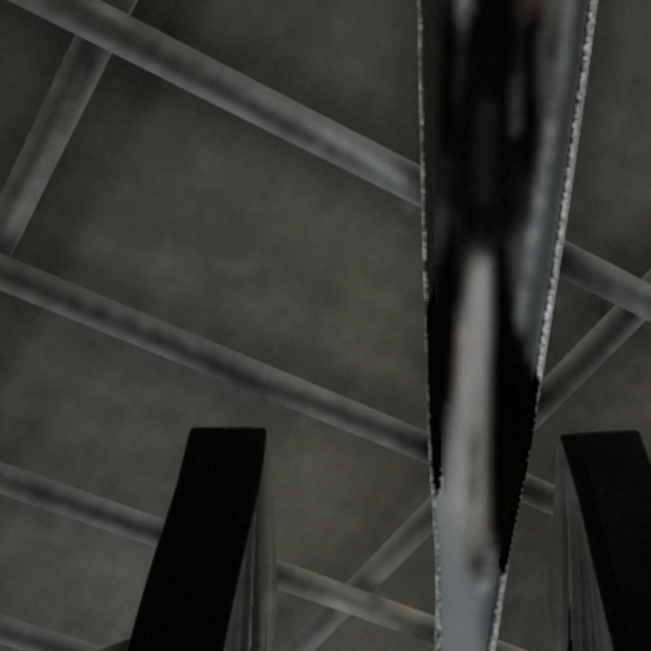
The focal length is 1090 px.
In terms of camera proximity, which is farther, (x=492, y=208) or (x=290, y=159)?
(x=290, y=159)

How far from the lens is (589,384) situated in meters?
0.137

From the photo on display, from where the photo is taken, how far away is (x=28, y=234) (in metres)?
0.125

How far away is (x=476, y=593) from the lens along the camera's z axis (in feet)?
0.330

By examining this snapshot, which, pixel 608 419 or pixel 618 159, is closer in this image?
pixel 618 159

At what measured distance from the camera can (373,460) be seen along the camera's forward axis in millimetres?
150

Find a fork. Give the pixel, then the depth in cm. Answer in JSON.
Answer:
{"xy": [492, 11], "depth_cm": 6.8}

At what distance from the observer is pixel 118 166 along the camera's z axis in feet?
0.388

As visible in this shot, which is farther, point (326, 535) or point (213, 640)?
point (326, 535)

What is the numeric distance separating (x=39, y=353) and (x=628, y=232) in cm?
7.3

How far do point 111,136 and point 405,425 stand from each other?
1.70 inches

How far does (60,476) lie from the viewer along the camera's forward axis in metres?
0.154

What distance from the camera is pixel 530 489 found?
0.113 m

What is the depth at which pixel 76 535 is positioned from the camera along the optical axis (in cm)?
16.3

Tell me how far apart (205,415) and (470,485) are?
0.196 feet

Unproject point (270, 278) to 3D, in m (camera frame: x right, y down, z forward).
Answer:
(-0.006, -0.006, 0.128)

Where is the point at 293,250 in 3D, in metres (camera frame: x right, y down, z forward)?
(-0.004, -0.009, 0.125)

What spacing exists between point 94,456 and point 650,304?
0.084 meters
